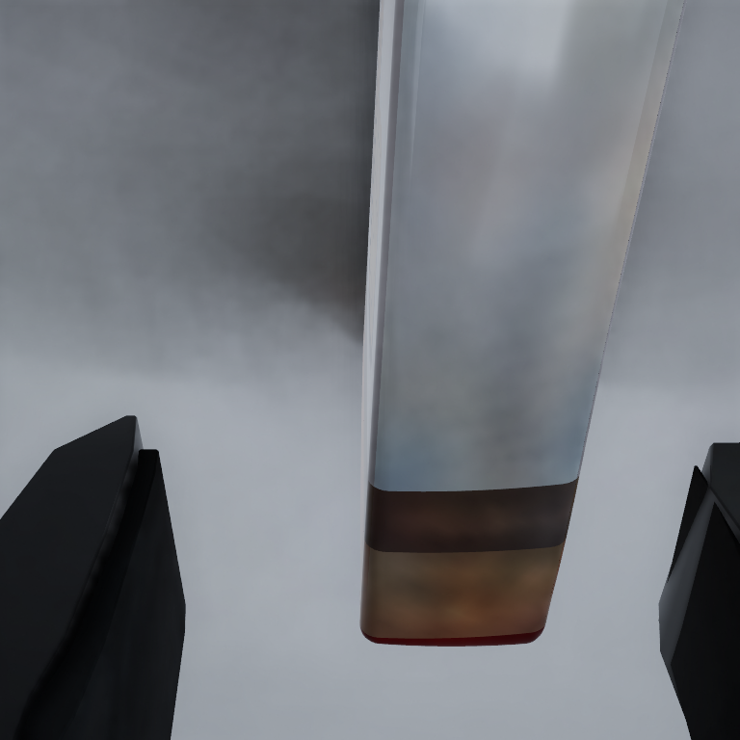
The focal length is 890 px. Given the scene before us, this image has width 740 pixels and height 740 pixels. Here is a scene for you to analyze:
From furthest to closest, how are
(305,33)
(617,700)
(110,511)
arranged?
(617,700) > (305,33) > (110,511)

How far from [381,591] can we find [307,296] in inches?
1.99

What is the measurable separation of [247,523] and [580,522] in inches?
2.07

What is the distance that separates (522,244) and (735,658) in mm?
43

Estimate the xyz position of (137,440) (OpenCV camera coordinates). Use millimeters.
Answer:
(-22, 7, 85)

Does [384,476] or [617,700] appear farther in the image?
[617,700]

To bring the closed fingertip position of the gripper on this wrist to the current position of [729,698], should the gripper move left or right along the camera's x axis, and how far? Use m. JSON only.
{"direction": "right", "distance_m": 0.026}

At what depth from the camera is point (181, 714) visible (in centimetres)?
17.0

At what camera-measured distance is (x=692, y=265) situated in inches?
4.45

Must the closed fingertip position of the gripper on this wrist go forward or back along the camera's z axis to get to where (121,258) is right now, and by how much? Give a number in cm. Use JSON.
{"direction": "forward", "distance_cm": 2.1}

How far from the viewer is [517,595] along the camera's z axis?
7.6cm

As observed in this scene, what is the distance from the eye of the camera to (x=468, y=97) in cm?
5.2

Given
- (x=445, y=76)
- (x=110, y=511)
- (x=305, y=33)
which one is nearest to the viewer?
(x=445, y=76)

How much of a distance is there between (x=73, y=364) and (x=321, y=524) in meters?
0.045

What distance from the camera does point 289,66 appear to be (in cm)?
9.9

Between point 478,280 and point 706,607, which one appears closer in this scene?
point 478,280

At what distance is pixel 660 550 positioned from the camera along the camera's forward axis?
143 mm

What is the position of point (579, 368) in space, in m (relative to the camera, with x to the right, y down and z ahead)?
(0.015, 0.000, 0.063)

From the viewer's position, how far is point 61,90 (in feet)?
0.332

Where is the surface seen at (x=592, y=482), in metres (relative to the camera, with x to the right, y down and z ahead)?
(0.034, 0.017, 0.134)

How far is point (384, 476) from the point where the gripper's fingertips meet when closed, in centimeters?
2.6

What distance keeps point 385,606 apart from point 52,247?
66 mm

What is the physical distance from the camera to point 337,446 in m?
0.131

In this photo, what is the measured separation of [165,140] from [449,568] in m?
0.062

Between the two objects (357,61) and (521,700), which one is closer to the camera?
(357,61)

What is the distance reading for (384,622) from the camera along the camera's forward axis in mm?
78

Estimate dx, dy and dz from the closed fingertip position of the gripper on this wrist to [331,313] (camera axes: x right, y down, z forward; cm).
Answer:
(-1.0, -2.5, 2.6)
